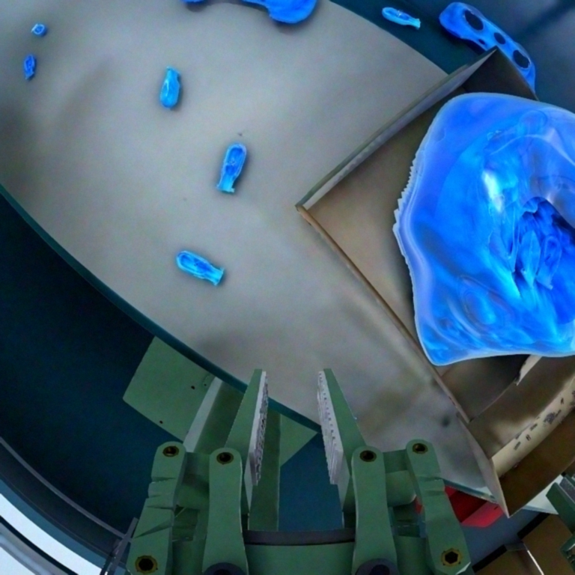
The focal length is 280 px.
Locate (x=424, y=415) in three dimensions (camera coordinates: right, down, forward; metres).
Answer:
(0.160, 0.149, 0.282)

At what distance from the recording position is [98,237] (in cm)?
24.2

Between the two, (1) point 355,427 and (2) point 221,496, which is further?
(1) point 355,427

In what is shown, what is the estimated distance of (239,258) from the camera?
0.25m

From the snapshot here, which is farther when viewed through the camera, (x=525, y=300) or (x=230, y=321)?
(x=230, y=321)

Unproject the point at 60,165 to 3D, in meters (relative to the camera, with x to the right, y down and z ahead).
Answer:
(-0.255, -0.137, 0.225)

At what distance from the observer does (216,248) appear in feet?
0.81

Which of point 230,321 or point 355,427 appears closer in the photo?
point 355,427

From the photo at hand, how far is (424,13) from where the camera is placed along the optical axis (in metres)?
0.19

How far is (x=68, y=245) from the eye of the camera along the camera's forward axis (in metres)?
0.24

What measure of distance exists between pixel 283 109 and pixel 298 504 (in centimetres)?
170.3

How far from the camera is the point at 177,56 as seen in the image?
20.6 centimetres

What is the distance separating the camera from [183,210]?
238 millimetres

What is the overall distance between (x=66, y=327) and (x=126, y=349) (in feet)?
1.19

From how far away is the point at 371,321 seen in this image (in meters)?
0.26

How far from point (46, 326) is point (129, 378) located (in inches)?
21.34

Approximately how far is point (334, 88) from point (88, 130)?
0.26 meters
